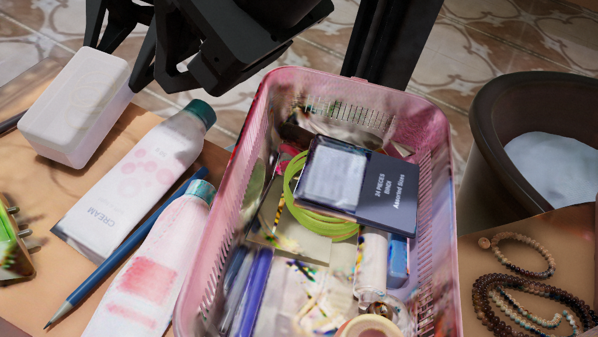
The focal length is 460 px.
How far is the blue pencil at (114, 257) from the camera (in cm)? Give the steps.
Actual size: about 14.8 cm
Opposite edges: (43, 329), (205, 167)
Size in the image = sqrt((205 - 43)^2 + (329 - 167)^2) = 229 px
Distance from the camera = focal length * actual size / size in the image = 460 * 14.8 / 229 = 29.7 cm
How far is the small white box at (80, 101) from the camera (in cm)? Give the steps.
Actual size: about 9.0 cm
Opposite edges: (42, 156), (113, 56)
Size in the image = sqrt((113 - 42)^2 + (156 - 56)^2) = 123 px
Distance from the camera = focal length * actual size / size in the image = 460 * 9.0 / 123 = 33.7 cm
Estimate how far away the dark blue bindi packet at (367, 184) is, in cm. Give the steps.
Actual size: about 8.5 cm
Opposite edges: (304, 165), (417, 200)
Size in the image = sqrt((417 - 304)^2 + (200 - 165)^2) = 118 px
Distance from the camera = focal length * actual size / size in the image = 460 * 8.5 / 118 = 33.1 cm
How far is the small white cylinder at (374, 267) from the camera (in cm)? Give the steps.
Actual size: about 2.1 cm
Opposite edges: (355, 266), (386, 269)
Size in the image = sqrt((386 - 355)^2 + (269 - 266)^2) = 31 px
Distance from the camera = focal length * actual size / size in the image = 460 * 2.1 / 31 = 31.2 cm
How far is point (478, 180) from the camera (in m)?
1.08
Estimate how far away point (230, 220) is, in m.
0.29
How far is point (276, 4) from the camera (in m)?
0.20
